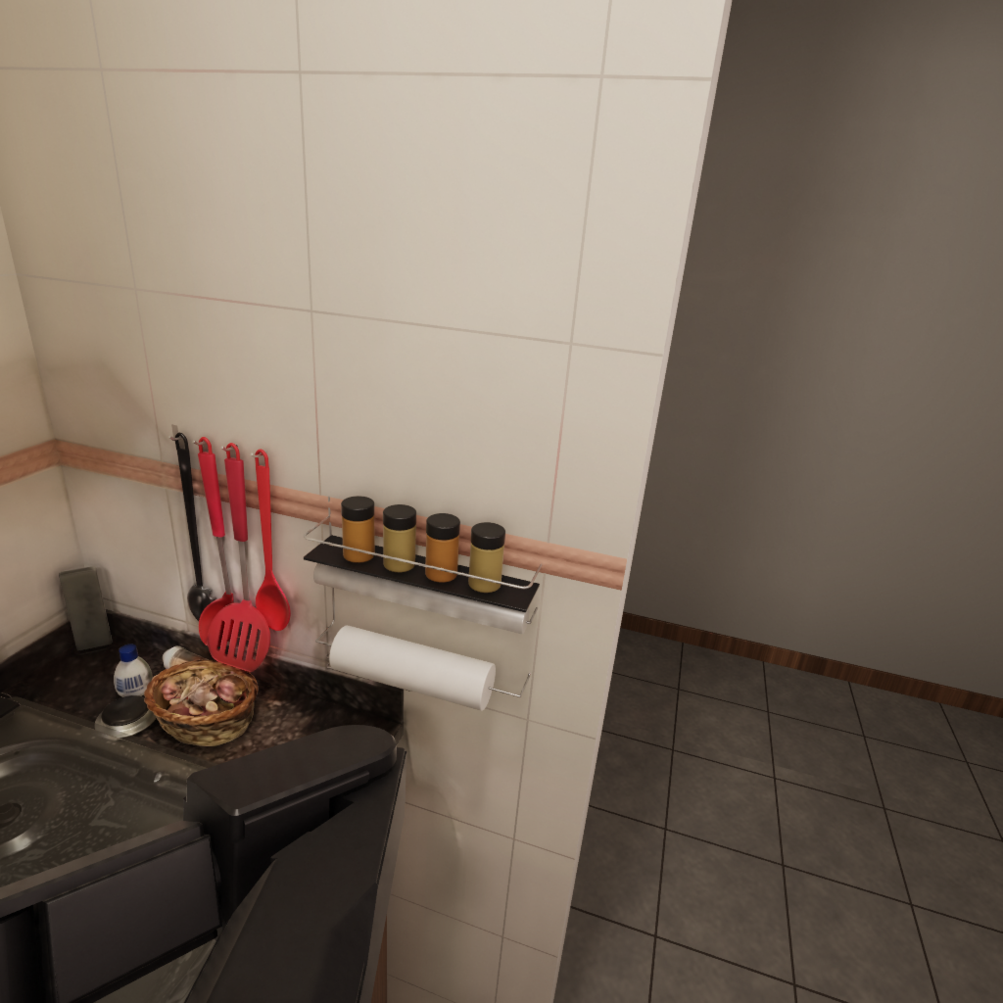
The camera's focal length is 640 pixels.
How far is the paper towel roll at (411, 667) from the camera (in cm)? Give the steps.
Real size ≈ 6.3 cm
Edge pixels: (405, 689), (418, 643)
Apparent size = sqrt((418 - 405)^2 + (689 - 643)^2) = 48 px
Depth = focal length * real size / apparent size = 640 * 6.3 / 48 = 84.0 cm
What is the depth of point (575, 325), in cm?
70.2
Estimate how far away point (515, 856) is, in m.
1.051
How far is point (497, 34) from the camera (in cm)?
62.2
